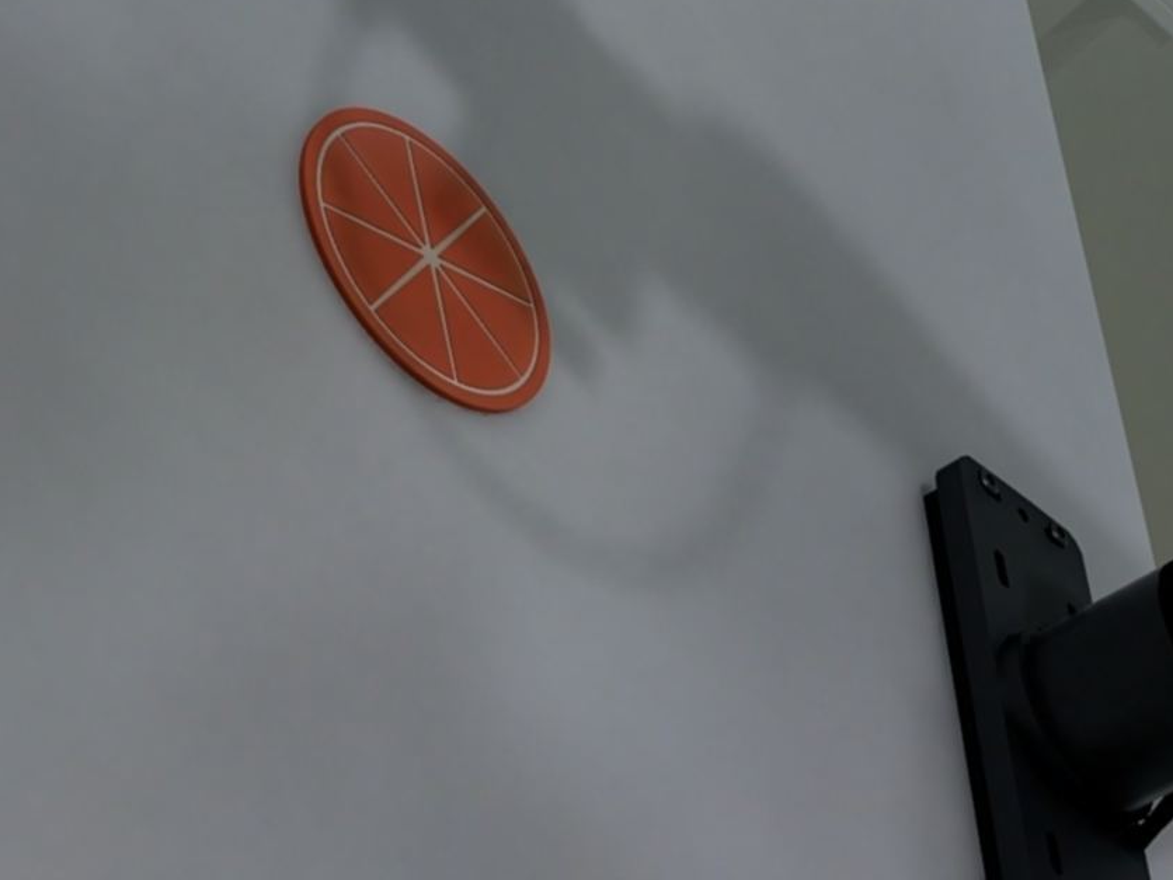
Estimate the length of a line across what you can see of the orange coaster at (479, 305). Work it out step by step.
True size ≈ 9.9 cm
Edge pixels: (327, 115), (521, 406)
Size in pixels = √((521 − 327)² + (406 − 115)²) = 350 px
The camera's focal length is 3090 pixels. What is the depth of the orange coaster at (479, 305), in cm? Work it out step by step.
Depth = focal length × true size / size in pixels = 3090 × 9.9 / 350 = 87.4 cm
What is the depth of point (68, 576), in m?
0.694
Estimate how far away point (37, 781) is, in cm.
65.3
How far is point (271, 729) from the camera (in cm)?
71.9
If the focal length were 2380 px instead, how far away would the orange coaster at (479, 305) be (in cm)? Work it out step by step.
Depth = focal length × true size / size in pixels = 2380 × 9.9 / 350 = 67.3 cm
